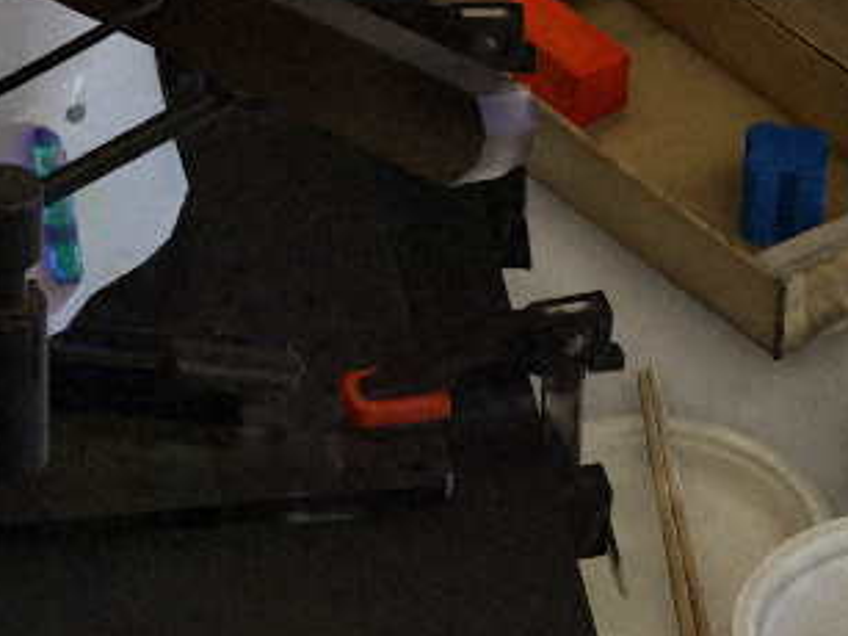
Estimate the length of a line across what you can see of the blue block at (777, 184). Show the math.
Physical size ≈ 3.6 cm
Endpoints: (740, 181), (825, 188)
Size in pixels = sqrt((825 - 740)^2 + (188 - 181)^2) = 85 px
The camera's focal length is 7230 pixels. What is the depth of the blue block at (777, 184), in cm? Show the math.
Distance = focal length * physical size / size in pixels = 7230 * 3.6 / 85 = 306.2 cm
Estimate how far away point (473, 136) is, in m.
2.119
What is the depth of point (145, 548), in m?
2.747
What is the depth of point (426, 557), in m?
2.743
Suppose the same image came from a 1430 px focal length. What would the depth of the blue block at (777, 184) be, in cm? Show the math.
Distance = focal length * physical size / size in pixels = 1430 * 3.6 / 85 = 60.6 cm
